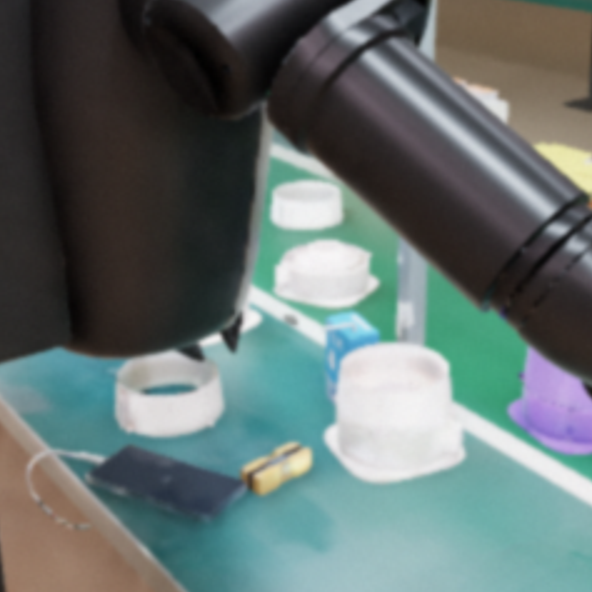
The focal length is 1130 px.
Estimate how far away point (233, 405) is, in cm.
133.8
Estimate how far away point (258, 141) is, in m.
0.801
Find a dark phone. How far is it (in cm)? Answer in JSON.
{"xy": [133, 475], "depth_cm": 117.9}
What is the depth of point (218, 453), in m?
1.238
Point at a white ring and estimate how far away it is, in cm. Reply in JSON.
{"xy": [178, 415], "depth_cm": 127.0}
